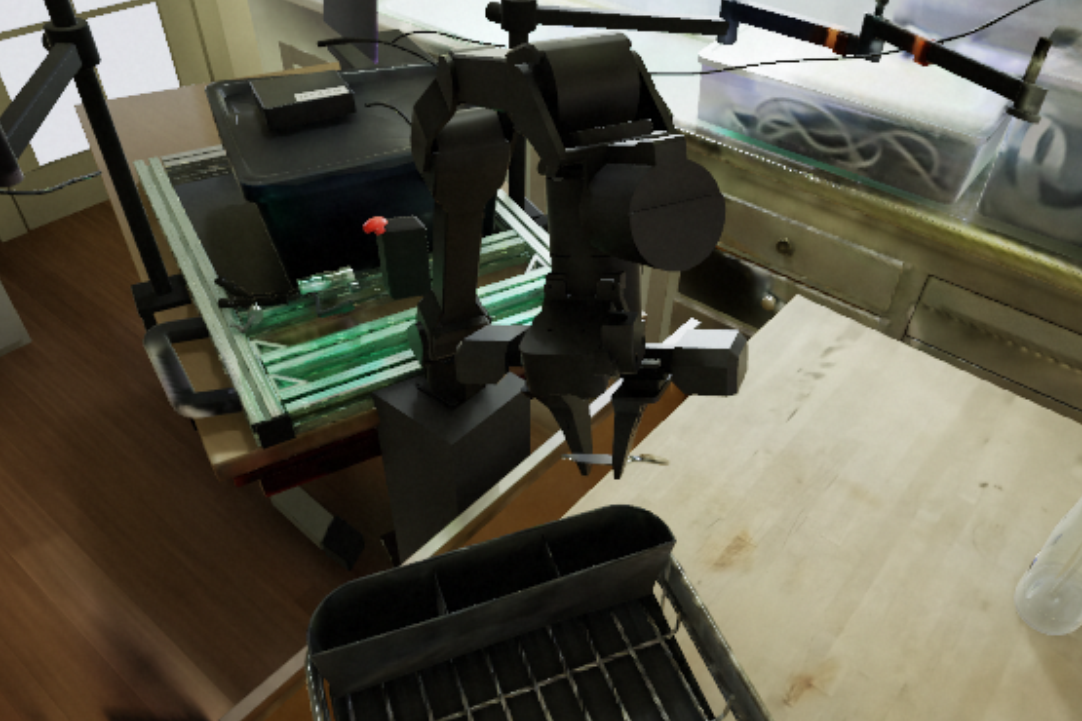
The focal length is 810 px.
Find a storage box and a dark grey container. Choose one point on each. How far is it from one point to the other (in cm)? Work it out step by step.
Storage box: at (753, 115), depth: about 161.4 cm
Dark grey container: at (527, 597), depth: about 66.3 cm
Offset in the image plane: about 82.0 cm
Depth offset = 161.4 - 66.3 = 95.1 cm
Straight-line distance = sqrt(offset in the image plane^2 + depth offset^2) = sqrt(82.0^2 + 95.1^2) = 125.6 cm
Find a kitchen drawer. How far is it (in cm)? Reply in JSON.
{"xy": [741, 225], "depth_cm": 166.4}
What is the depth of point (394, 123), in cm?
117.1
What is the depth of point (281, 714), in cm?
78.9
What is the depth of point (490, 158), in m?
0.70
